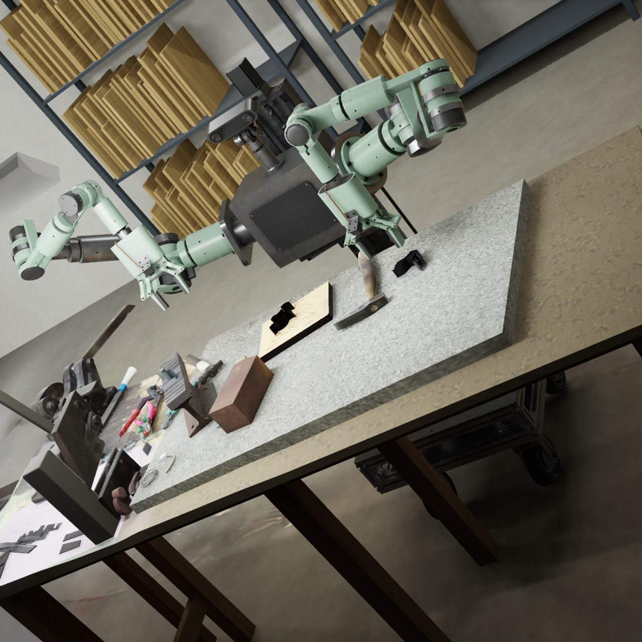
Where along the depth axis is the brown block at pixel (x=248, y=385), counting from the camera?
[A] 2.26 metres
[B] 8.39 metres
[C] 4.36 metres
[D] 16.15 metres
[A] 2.26 metres
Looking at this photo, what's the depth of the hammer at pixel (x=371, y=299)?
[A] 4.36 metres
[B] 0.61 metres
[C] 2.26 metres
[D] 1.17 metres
[C] 2.26 metres
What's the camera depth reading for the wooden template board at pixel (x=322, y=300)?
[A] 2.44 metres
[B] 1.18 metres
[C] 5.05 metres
[A] 2.44 metres
